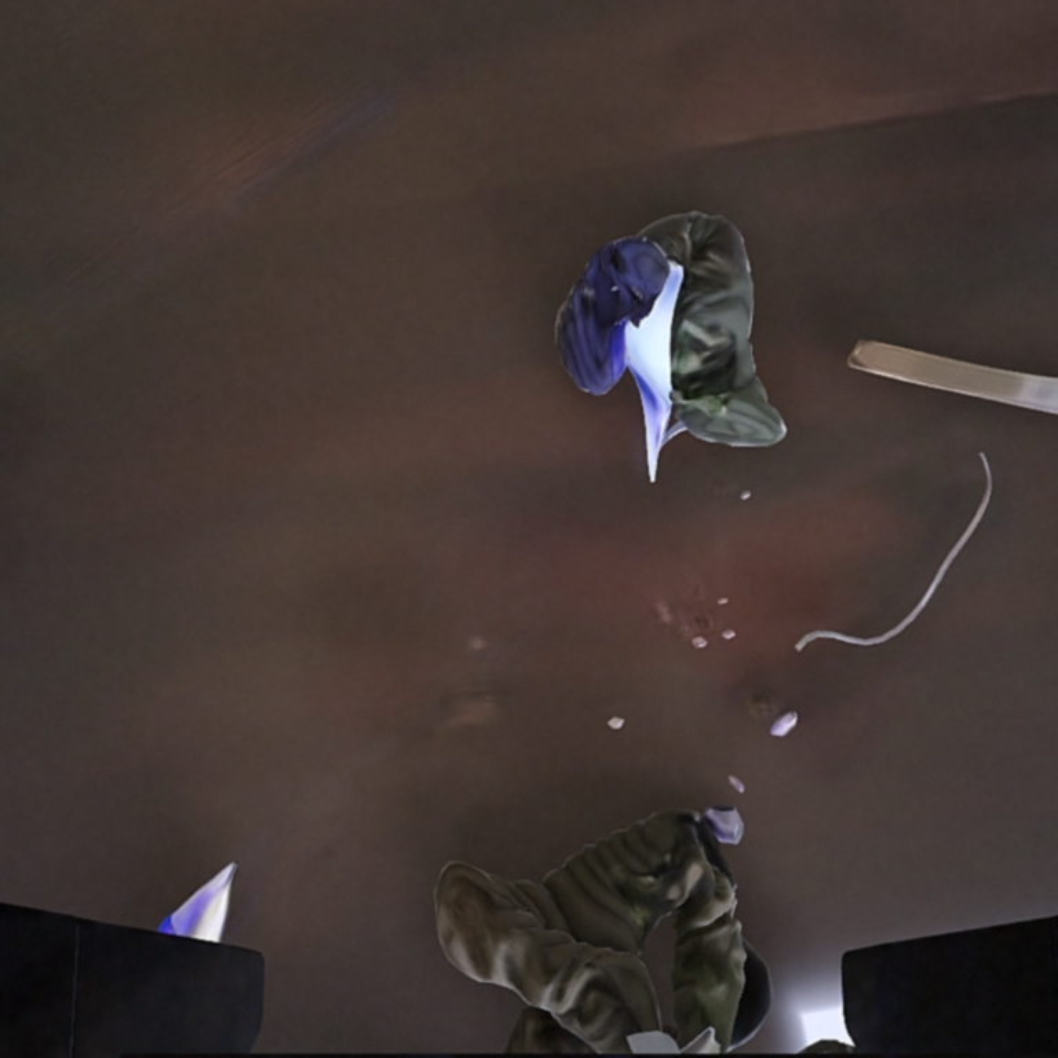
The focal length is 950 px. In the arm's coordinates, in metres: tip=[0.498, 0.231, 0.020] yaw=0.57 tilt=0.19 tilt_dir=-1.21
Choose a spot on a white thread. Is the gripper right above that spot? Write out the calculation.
White thread: pixel (864, 641)
Where the gripper would land: (556, 830)
Gap right in the picture ≈ 0.061 m
Gap up in the picture ≈ 0.040 m
Picture right, in the arm's axes = (cos(yaw), sin(yaw)) = (cos(0.57), sin(0.57)) = (0.842, 0.540)
Picture up, in the arm's axes = (-sin(yaw), cos(yaw)) = (-0.540, 0.842)
Move = gap right · picture right + gap up · picture up = 0.061 · (0.842, 0.540) + 0.040 · (-0.540, 0.842) = (0.030, 0.067) m
New position = tip + move = (0.498, 0.231) + (0.030, 0.067) = (0.528, 0.298) m
Distance to move = √(0.030² + 0.067²) = 0.073 m
Lined up (within 0.02 m)? 0.073 ≥ 0.02, so no
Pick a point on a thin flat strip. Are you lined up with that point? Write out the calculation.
Thin flat strip: pixel (900, 369)
Where the gripper would land: (556, 830)
Gap right in the picture ≈ 0.068 m
Gap up in the picture ≈ 0.094 m
Picture right, in the arm's axes = (cos(yaw), sin(yaw)) = (cos(0.57), sin(0.57)) = (0.842, 0.540)
Picture up, in the arm's axes = (-sin(yaw), cos(yaw)) = (-0.540, 0.842)
Move = gap right · picture right + gap up · picture up = 0.068 · (0.842, 0.540) + 0.094 · (-0.540, 0.842) = (0.006, 0.116) m
New position = tip + move = (0.498, 0.231) + (0.006, 0.116) = (0.504, 0.347) m
Distance to move = √(0.006² + 0.116²) = 0.116 m
Lined up (within 0.02 m)? 0.116 ≥ 0.02, so no
